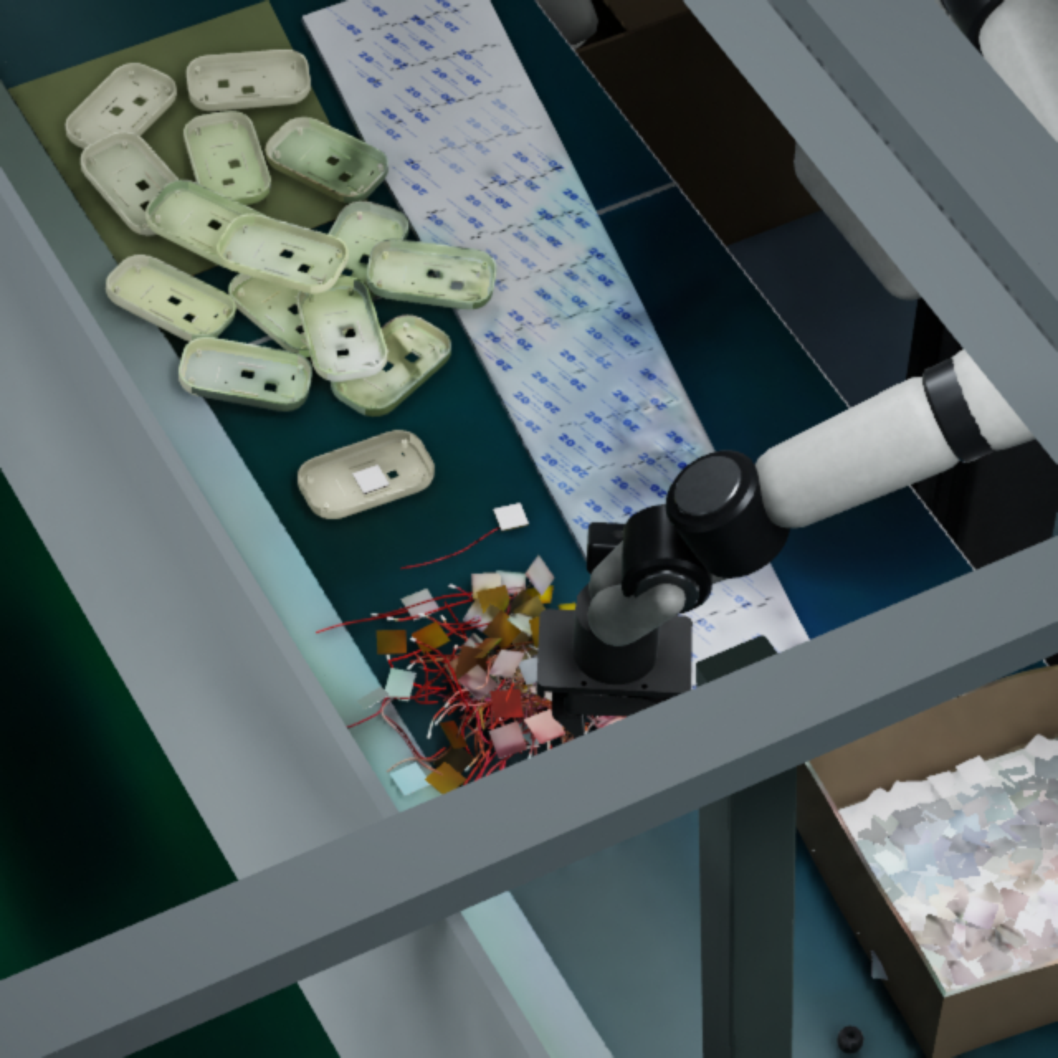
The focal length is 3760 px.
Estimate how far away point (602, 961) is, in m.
2.51
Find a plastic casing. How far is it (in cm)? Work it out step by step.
Position in the image: (352, 308)
Edge pixels: (305, 340), (378, 319)
Span in pixels = sqrt((378 - 305)**2 + (340 - 319)**2) = 76 px
Actual span ~ 6.0 cm
Depth = focal length * actual span / span in pixels = 3760 * 6.0 / 76 = 296.8 cm
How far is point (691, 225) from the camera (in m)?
2.94
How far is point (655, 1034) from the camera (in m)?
2.48
